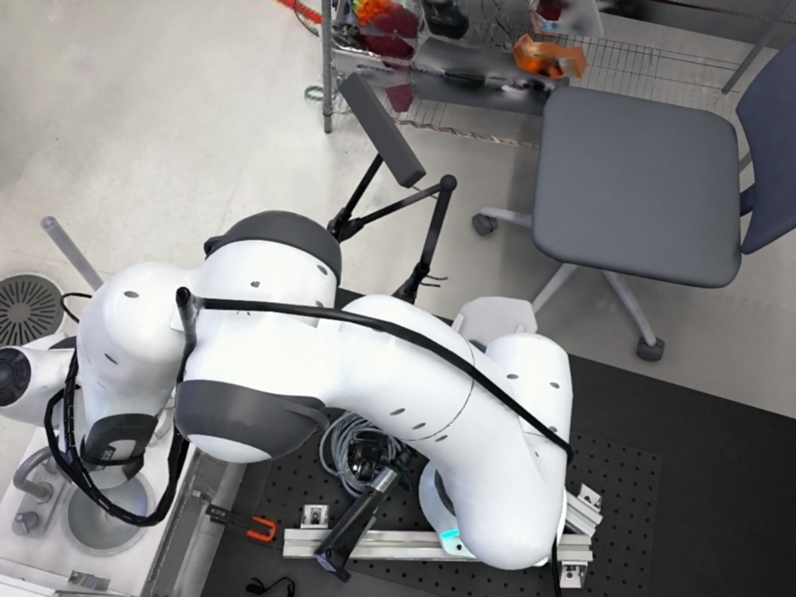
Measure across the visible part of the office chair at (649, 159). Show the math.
Physical size ≈ 55.5 cm
Opposite edges: (578, 87), (741, 253)
Apparent size = √((741 − 578)² + (253 − 87)²) = 233 px
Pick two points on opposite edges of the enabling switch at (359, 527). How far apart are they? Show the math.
Physical size ≈ 22.1 cm
Opposite edges: (328, 570), (416, 452)
Apparent size = √((416 − 328)² + (570 − 452)²) = 147 px
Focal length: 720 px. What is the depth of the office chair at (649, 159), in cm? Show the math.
Distance from the camera = focal length × physical size / apparent size = 720 × 55.5 / 233 = 171.5 cm
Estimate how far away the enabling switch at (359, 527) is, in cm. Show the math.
Distance from the camera = focal length × physical size / apparent size = 720 × 22.1 / 147 = 108.2 cm
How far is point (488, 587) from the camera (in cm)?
107.9
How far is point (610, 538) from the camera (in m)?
1.12
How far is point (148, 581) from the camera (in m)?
1.31
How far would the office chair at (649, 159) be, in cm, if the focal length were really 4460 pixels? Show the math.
Distance from the camera = focal length × physical size / apparent size = 4460 × 55.5 / 233 = 1062.4 cm
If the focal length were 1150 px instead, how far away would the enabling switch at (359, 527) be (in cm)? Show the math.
Distance from the camera = focal length × physical size / apparent size = 1150 × 22.1 / 147 = 172.9 cm
